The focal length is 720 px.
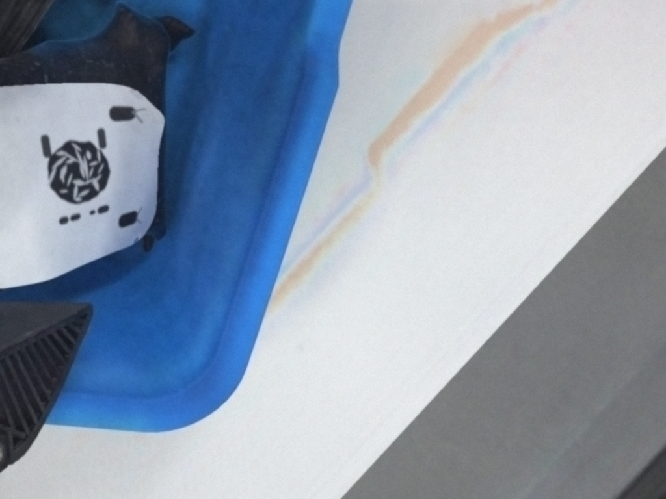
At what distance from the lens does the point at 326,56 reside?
0.664 ft

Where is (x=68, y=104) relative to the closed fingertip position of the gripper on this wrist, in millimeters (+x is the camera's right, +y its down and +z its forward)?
(-4, -13, 17)

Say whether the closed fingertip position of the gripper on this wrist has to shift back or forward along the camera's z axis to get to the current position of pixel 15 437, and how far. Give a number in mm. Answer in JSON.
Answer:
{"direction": "back", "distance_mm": 40}

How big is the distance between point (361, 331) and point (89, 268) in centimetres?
11.9

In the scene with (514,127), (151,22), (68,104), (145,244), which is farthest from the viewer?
(514,127)

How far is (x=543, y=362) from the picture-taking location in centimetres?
131.5

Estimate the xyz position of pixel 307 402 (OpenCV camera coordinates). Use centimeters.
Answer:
(-1.1, 6.8, 32.0)

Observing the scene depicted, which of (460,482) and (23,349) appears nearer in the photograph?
(23,349)

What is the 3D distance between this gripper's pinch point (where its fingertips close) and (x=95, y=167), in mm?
28

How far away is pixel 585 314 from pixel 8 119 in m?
1.25

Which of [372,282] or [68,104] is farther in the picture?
[372,282]

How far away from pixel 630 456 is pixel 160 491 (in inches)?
53.52

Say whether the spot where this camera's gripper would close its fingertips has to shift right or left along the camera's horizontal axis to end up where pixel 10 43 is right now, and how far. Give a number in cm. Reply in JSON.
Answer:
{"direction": "left", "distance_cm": 2.7}

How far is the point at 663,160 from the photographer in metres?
1.26

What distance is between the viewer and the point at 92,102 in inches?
8.47

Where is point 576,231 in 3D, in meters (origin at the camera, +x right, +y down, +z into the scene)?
(0.113, -0.008, 0.335)

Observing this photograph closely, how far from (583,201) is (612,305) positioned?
107.4 cm

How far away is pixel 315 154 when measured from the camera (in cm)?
20.5

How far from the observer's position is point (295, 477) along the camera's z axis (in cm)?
33.0

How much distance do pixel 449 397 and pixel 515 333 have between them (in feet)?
0.53

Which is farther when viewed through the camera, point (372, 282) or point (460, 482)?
point (460, 482)

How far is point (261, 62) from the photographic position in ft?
0.72

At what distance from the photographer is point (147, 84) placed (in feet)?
0.75

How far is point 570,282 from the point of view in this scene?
127.8cm

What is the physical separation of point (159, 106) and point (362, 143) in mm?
90

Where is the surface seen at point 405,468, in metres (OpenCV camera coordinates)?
(0.130, 0.393, 1.297)

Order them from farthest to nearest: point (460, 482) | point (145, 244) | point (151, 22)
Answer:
point (460, 482)
point (145, 244)
point (151, 22)
